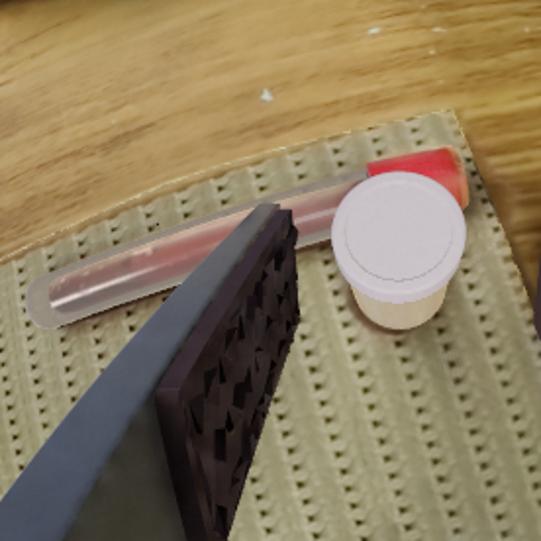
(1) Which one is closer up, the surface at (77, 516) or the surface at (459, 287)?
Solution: surface at (77, 516)
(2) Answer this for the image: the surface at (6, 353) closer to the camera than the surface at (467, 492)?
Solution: no
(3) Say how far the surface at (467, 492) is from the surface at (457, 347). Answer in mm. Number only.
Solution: 32
